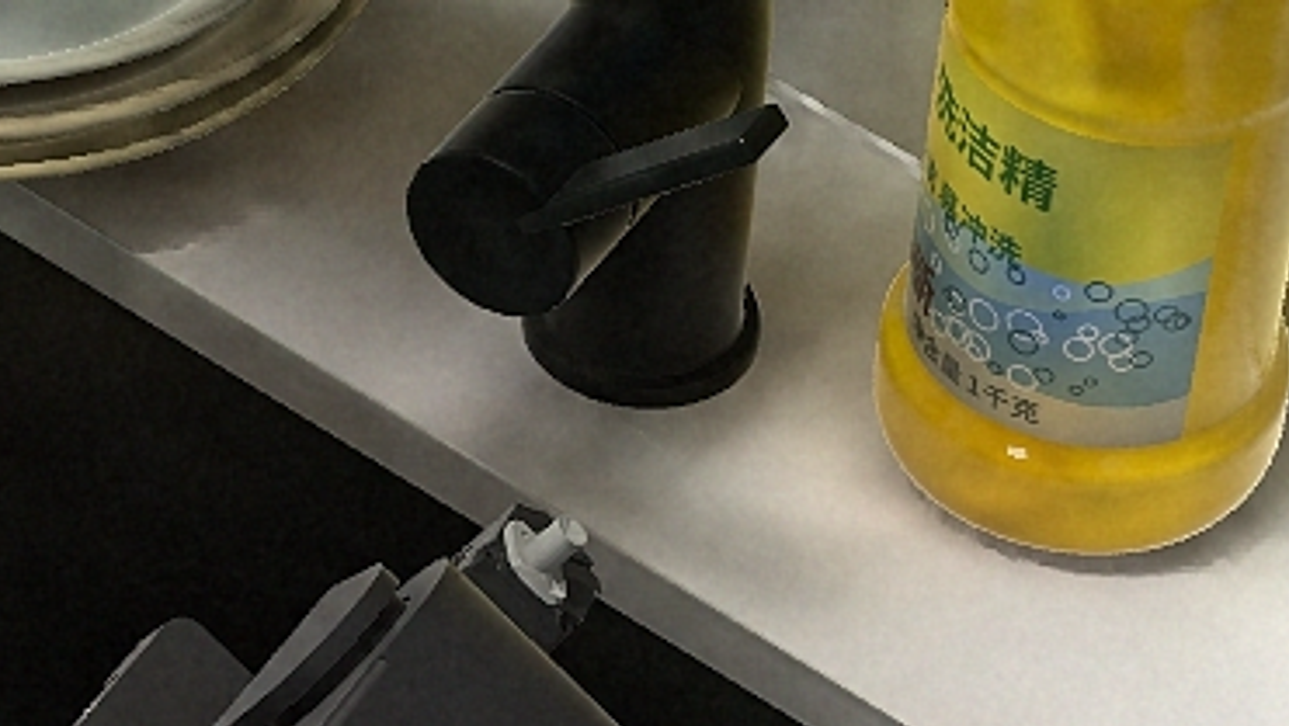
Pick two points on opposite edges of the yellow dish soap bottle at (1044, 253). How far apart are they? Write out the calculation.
Physical size ≈ 8.0 cm
Edges: (914, 234), (1284, 288)
Size in pixels = √((1284 - 914)² + (288 - 234)²) = 374 px
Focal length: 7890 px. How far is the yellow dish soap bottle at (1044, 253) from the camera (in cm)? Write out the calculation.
Distance from the camera = focal length · physical size / size in pixels = 7890 · 8.0 / 374 = 168.8 cm
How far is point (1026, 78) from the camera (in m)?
1.644
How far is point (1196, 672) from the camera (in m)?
1.707
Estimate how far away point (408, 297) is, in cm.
178.6
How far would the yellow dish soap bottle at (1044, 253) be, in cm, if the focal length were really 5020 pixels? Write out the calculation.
Distance from the camera = focal length · physical size / size in pixels = 5020 · 8.0 / 374 = 107.4 cm
